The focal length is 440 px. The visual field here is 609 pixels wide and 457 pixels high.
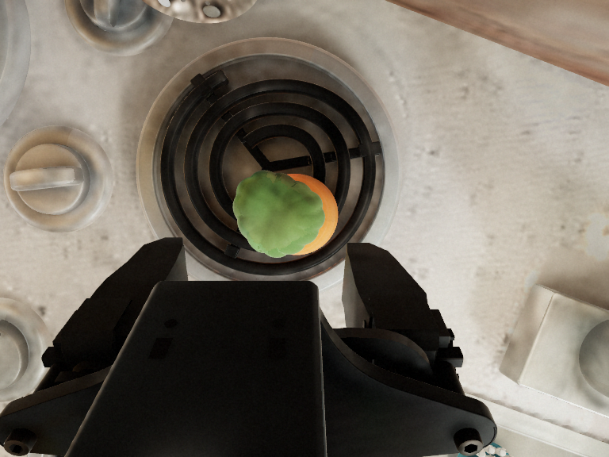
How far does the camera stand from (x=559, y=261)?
0.230m

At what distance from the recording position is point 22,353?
22.2cm

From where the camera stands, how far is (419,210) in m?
0.229

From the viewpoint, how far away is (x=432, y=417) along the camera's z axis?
8.7 centimetres

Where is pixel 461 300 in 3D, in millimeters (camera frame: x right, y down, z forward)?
(83, 38, 231)

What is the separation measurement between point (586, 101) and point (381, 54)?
0.109m

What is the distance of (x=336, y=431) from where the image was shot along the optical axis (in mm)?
88

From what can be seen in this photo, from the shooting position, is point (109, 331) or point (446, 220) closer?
point (109, 331)

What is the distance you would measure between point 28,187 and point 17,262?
0.047 m

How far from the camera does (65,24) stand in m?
0.223

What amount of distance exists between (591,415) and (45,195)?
1.007 ft

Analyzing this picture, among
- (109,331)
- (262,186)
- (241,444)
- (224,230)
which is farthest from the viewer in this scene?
(224,230)

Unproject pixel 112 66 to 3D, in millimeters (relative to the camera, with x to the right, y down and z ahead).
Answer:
(-98, -83, 224)

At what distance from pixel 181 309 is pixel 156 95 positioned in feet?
0.606

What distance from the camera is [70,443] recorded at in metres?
0.090

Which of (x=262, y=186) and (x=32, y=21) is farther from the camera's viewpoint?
(x=32, y=21)

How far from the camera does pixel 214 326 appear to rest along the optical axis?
65mm
